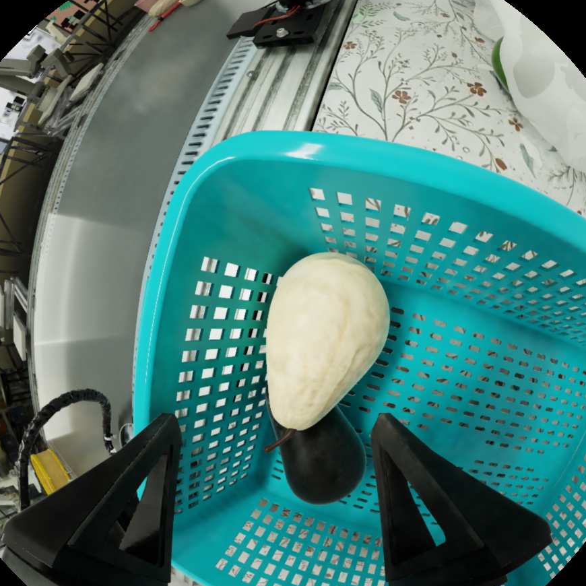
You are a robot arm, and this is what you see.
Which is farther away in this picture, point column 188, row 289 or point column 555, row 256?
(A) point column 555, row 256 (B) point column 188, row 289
(B)
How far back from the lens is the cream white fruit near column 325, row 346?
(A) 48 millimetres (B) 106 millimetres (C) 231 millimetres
(B)
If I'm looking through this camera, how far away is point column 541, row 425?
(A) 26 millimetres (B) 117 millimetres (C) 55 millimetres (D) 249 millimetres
(B)
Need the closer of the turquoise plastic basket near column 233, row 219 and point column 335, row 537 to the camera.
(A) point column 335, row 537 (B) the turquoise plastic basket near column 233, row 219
(B)
